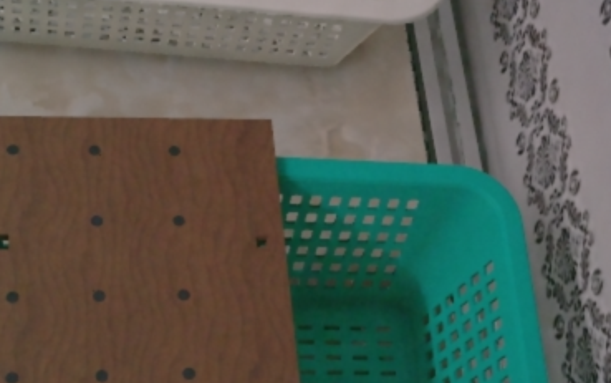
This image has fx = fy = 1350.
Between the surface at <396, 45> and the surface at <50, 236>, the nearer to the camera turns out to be the surface at <50, 236>.
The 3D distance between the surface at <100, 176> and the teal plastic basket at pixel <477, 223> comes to 20.3 cm.
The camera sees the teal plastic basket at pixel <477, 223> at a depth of 72.2 cm.
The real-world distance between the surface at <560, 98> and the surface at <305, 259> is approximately 16.9 cm.
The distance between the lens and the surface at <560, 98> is 75.7 cm.
